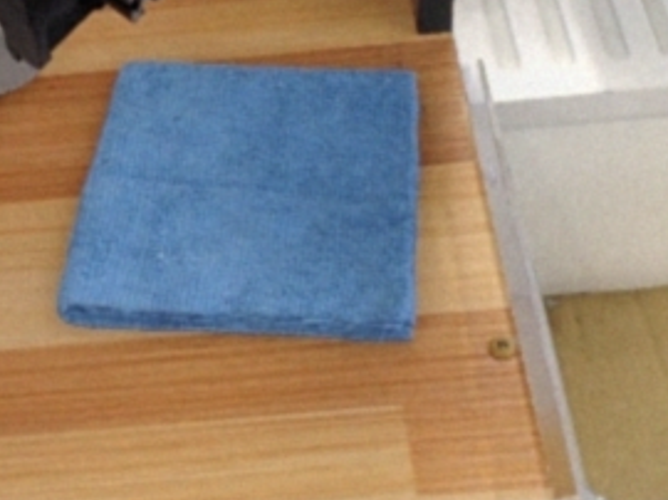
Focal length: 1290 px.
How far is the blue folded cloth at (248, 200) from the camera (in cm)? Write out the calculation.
Physical size ≈ 10.4 cm
Opposite edges: (82, 195), (417, 206)
Size in the image = √((417 - 82)² + (206 - 195)²) = 335 px
Depth = focal length × physical size / size in the image = 1290 × 10.4 / 335 = 40.0 cm
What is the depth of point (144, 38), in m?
0.453
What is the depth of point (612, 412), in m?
0.470
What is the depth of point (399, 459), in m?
0.344
